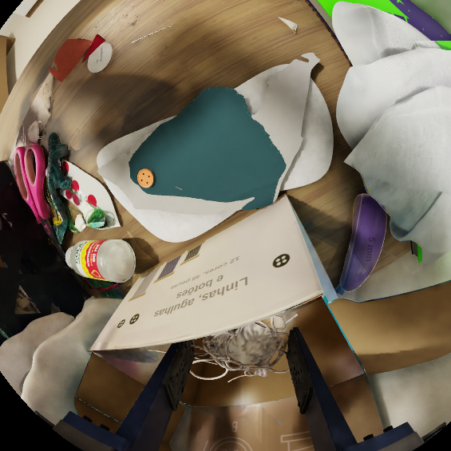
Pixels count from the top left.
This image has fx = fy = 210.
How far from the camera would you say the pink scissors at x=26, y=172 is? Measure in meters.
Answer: Depth: 0.136 meters.
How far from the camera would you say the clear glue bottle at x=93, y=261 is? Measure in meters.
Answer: Depth: 0.131 meters.
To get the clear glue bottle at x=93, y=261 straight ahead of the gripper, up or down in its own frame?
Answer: It's up.
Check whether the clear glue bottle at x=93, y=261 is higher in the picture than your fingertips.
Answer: Yes.
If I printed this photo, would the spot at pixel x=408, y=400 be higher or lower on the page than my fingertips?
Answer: In the photo, the spot at pixel x=408, y=400 appears lower than the fingertips.
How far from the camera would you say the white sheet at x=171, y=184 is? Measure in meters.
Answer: Depth: 0.136 meters.
